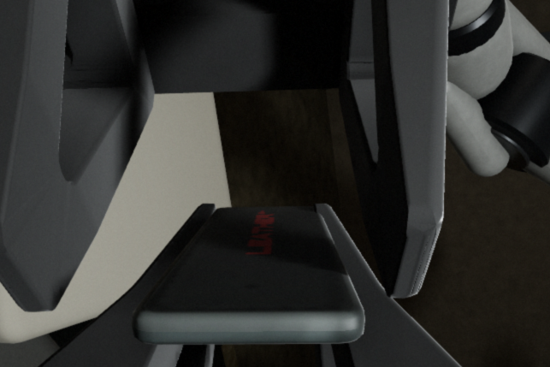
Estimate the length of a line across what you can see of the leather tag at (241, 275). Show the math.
Real span ≈ 2.1 cm
Edge pixels: (161, 276), (348, 274)
Span in the image = √((348 − 161)² + (276 − 274)²) = 187 px
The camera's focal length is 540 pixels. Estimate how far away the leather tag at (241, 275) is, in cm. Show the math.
Depth = focal length × real span / span in the image = 540 × 2.1 / 187 = 6.1 cm
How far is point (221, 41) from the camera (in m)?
0.12
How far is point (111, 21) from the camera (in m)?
0.10
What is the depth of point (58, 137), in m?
0.06
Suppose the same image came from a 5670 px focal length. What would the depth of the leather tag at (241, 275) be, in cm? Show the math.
Depth = focal length × real span / span in the image = 5670 × 2.1 / 187 = 63.7 cm
